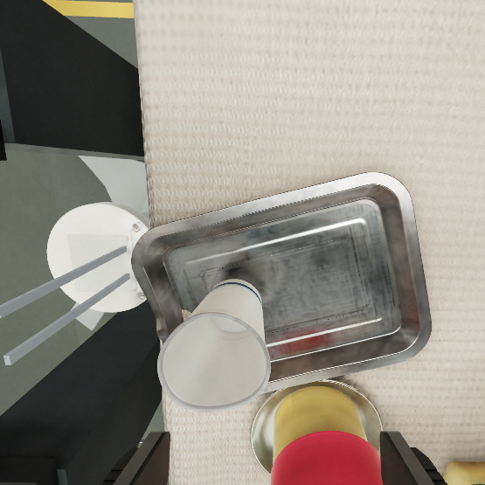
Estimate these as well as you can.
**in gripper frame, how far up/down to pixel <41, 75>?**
10.0 inches up

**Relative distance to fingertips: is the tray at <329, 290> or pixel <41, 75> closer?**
the tray

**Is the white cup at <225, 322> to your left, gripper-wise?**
yes

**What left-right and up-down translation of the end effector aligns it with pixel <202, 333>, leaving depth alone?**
2.6 inches to the left / 0.4 inches up

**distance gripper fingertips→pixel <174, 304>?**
about 7.0 inches

